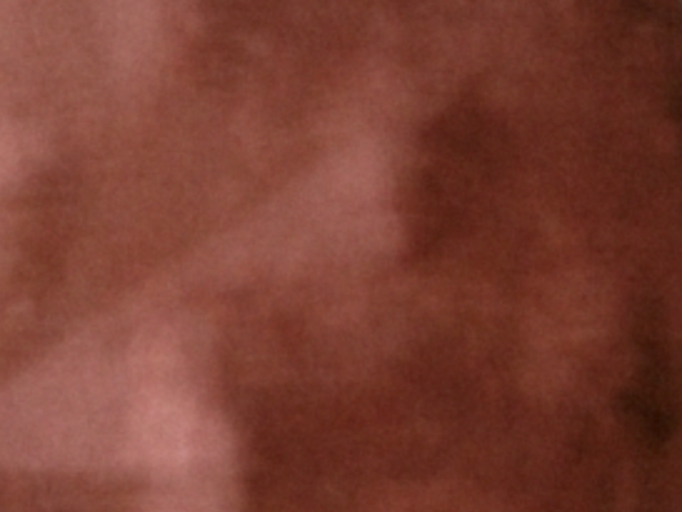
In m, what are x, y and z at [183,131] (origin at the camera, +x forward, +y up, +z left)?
(0.090, 0.008, 0.010)

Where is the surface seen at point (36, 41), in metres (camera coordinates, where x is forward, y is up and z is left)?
(0.096, 0.015, 0.022)

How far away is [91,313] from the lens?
0.089 m

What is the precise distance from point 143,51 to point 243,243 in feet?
0.051

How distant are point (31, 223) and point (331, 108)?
0.85 inches

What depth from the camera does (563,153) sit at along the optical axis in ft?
0.294

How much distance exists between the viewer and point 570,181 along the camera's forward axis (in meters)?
0.089

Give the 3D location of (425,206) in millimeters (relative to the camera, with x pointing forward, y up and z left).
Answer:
(86, 3, -5)

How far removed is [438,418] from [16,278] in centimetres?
3.0

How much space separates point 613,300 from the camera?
0.086 meters

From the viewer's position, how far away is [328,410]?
0.277ft

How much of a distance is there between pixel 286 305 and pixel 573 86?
0.96 inches

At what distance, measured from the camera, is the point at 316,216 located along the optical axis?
0.087 m

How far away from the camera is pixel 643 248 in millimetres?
89

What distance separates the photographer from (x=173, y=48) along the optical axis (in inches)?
3.56

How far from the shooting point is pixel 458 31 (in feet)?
0.296

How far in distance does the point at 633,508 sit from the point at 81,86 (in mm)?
46
